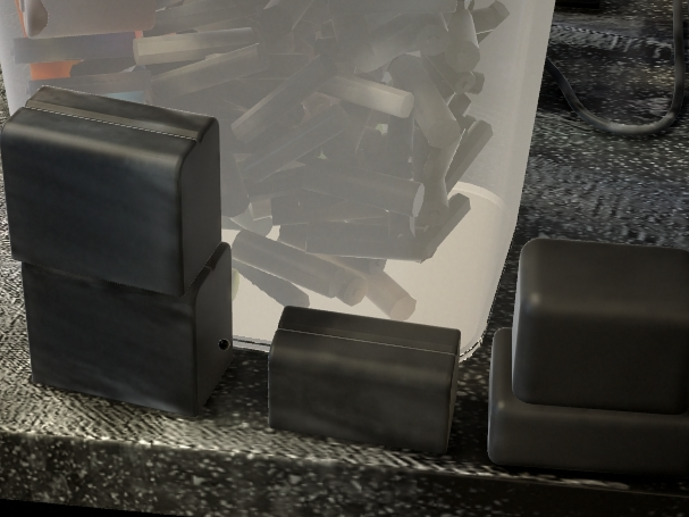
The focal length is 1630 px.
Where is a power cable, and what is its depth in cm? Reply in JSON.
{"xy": [679, 41], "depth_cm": 92.5}
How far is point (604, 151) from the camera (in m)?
0.831
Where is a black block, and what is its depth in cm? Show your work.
Pixel: (561, 402)
Edge pixels: (591, 471), (608, 242)
Span in the image = √((608 − 591)² + (471 − 242)²) = 230 px
Real span ≈ 8.7 cm
Depth = focal length × real span ÷ span in the image = 1630 × 8.7 ÷ 230 = 61.7 cm
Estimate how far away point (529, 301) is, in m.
0.589
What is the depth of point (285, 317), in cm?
63.7
